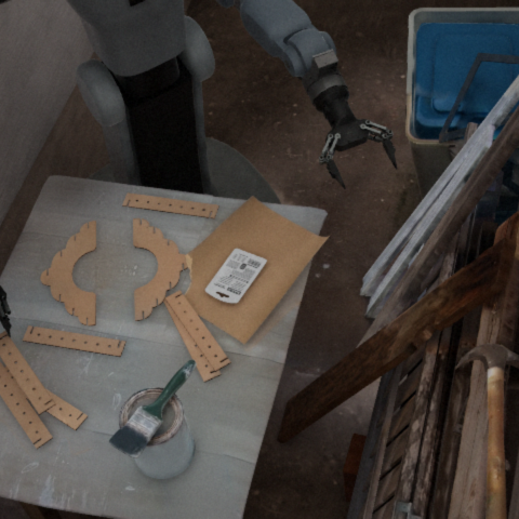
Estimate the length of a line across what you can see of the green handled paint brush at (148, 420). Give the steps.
Physical size: about 17.9 cm
Edge pixels: (121, 451), (192, 372)
Apparent size = sqrt((192 - 121)^2 + (451 - 372)^2) = 106 px
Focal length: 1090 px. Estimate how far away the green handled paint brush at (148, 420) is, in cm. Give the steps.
Depth = focal length * physical size / apparent size = 1090 * 17.9 / 106 = 184.1 cm
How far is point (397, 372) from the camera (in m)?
2.336
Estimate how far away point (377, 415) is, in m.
2.456
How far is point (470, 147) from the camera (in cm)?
235.7
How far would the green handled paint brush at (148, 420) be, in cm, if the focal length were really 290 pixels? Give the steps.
Depth = focal length * physical size / apparent size = 290 * 17.9 / 106 = 49.0 cm
